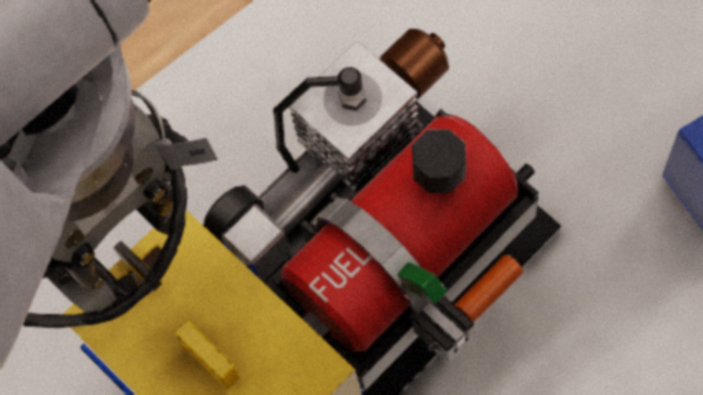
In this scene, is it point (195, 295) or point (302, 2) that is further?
point (302, 2)

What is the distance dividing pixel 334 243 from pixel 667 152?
0.915ft

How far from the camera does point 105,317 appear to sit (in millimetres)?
626

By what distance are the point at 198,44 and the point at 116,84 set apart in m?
0.44

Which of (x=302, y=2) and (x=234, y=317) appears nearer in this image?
(x=234, y=317)

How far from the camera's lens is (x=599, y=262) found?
0.94m

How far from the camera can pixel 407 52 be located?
859mm

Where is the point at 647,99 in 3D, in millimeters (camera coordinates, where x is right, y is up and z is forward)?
(195, 65, 977)

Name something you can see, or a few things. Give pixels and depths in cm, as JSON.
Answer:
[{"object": "orange cylinder", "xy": [508, 274], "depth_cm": 82.0}]

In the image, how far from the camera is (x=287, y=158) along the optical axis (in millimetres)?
878

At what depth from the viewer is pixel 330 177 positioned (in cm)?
86.8

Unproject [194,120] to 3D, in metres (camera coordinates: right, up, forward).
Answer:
(-0.105, 0.052, 0.993)

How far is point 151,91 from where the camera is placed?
1.00m

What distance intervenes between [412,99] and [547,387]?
0.21 meters

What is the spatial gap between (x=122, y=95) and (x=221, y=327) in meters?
0.23

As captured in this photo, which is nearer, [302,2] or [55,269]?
[55,269]

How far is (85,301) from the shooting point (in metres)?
0.71

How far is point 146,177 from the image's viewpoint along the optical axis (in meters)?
0.67
